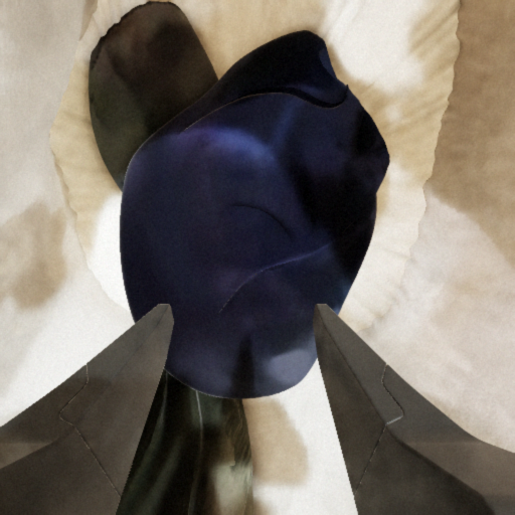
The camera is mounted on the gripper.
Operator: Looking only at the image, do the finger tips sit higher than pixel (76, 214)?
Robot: No.
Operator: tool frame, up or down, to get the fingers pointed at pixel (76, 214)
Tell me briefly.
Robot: Go down.
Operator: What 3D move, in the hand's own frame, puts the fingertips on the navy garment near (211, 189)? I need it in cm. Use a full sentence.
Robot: In the tool frame, the navy garment is offset from the fingertips by 3.1 cm left, 0.8 cm up and 13.3 cm forward.
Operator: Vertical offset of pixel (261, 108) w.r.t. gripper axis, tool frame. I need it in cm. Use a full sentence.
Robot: According to the wrist camera, pixel (261, 108) sits relative to the claw's center line at 6.3 cm up.
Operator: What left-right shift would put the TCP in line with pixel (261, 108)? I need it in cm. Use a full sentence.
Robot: In the left-right direction, pixel (261, 108) is displaced from the claw by 0.9 cm right.
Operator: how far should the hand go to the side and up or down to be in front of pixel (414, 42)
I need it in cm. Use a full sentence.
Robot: To line the gripper up with pixel (414, 42), it should move 14.0 cm right and 11.0 cm up.
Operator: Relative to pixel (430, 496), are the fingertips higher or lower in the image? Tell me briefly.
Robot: In the image, the fingertips appear higher than pixel (430, 496).
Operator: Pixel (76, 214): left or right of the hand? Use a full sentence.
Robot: From the hand's current position, pixel (76, 214) is to the left.
